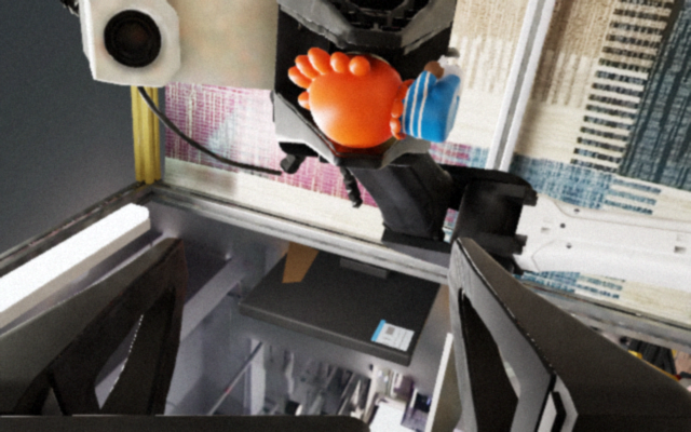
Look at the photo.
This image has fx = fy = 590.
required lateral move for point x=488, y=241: Right.
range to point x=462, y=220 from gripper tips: 41.2 centimeters.
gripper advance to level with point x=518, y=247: 27.9 centimeters.
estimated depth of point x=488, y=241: 53.0 centimeters.
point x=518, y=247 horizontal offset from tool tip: 15.9 centimeters right.
